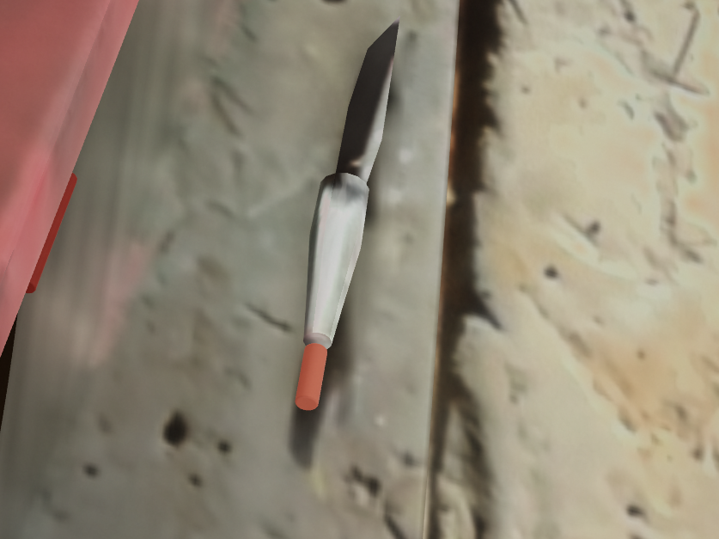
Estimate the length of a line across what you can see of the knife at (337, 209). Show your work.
Actual size ≈ 1.8 cm
Endpoints: (315, 205), (365, 215)
Apparent size = √((365 − 315)² + (215 − 205)²) = 51 px
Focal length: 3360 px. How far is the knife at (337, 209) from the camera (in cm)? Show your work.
Depth = focal length × actual size / apparent size = 3360 × 1.8 / 51 = 118.6 cm
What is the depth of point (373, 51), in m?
1.26
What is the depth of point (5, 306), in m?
1.05
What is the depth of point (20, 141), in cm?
107.4
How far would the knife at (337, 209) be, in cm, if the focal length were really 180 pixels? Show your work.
Depth = focal length × actual size / apparent size = 180 × 1.8 / 51 = 6.4 cm
